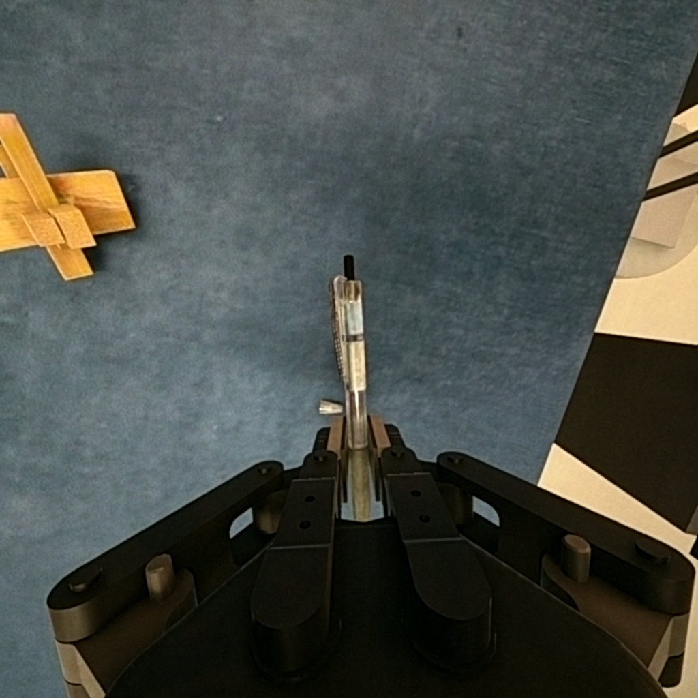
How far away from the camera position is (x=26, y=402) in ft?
0.681

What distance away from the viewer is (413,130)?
0.605ft

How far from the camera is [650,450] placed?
0.877 feet

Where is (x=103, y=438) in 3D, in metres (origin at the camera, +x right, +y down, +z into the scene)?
(-0.168, 0.061, 0.212)

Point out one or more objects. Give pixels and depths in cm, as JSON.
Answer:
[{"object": "wooden cross shaped puzzle", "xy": [68, 207], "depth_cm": 15.0}]

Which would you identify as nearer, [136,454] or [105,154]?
[105,154]

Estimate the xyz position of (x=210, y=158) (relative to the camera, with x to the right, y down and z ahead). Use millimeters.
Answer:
(-83, -114, 186)

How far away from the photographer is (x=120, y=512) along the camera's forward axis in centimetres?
22.1

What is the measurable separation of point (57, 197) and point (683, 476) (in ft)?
1.472

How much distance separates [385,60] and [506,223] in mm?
118

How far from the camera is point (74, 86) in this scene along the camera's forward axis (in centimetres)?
17.9

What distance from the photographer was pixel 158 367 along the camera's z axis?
0.672ft

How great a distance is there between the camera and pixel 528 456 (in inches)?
8.56

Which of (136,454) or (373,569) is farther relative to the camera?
(136,454)

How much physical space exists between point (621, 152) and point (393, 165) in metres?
0.138

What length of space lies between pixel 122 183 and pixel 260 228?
0.282 feet

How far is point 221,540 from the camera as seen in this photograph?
0.271 feet

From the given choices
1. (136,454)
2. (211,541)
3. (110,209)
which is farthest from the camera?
(136,454)
